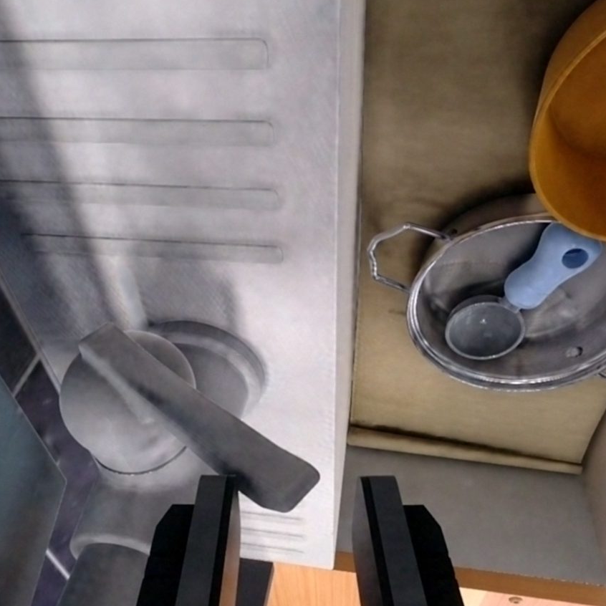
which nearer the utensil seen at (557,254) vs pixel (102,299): Pixel (102,299).
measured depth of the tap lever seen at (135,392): 12.5 cm.
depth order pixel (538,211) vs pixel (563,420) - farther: Pixel (563,420).
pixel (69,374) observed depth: 13.9 cm.
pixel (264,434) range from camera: 22.7 cm.
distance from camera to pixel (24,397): 20.2 cm.
